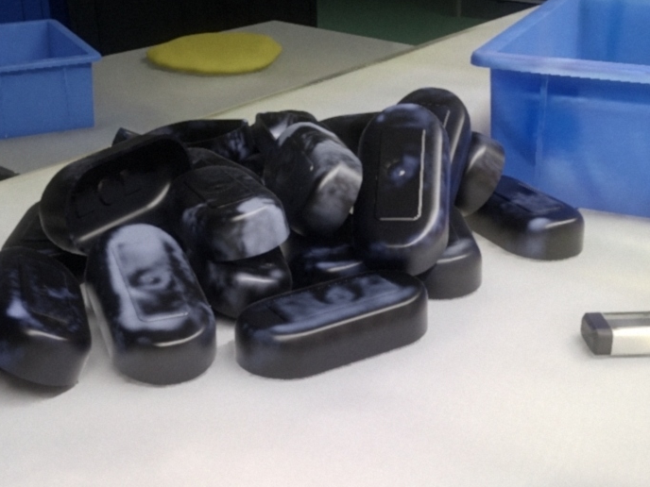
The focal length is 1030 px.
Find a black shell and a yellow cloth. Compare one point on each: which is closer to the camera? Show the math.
Black shell: at (291, 170), depth ≈ 31.4 cm
Yellow cloth: at (248, 53), depth ≈ 90.1 cm
Depths: 31.4 < 90.1
Answer: black shell
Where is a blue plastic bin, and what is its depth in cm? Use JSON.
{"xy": [620, 89], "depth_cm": 34.3}
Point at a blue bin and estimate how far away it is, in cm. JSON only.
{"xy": [54, 81], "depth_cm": 72.5}
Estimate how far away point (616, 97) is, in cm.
34.5
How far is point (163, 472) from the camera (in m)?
0.227
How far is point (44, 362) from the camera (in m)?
0.247
